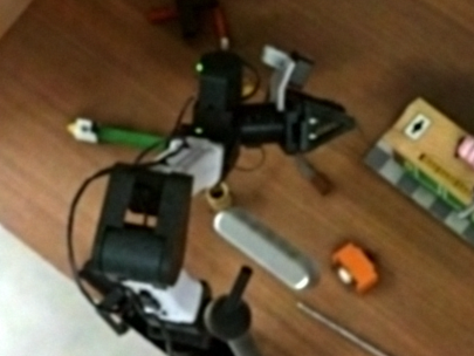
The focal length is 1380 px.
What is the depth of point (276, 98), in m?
1.830
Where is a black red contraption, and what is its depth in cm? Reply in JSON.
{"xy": [185, 21], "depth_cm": 207.6}
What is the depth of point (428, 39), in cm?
208.0
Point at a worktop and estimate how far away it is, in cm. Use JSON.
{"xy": [444, 150], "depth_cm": 189.0}
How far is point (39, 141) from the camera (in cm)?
205.6
